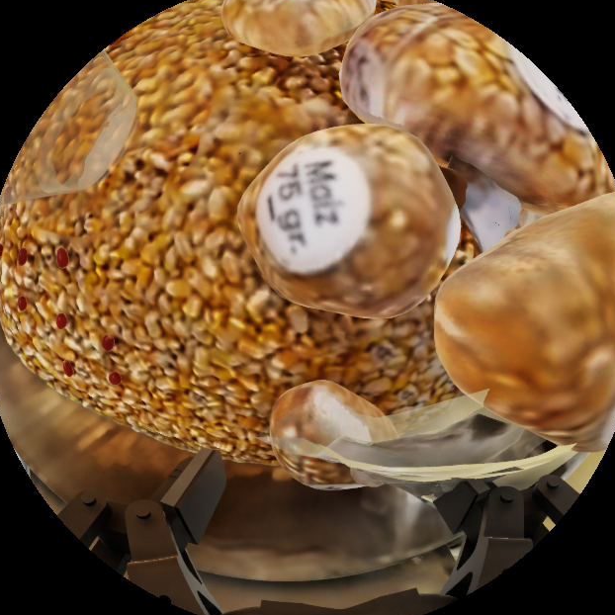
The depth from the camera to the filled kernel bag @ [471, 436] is 4.4 cm.
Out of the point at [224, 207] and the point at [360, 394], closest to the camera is the point at [224, 207].
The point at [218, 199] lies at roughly 7.5 cm from the camera.
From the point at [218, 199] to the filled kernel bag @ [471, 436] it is 11.4 cm.
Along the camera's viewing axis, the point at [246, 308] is 8.8 cm out.
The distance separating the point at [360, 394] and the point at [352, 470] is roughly 4.6 cm.
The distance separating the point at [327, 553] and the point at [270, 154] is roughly 18.6 cm.
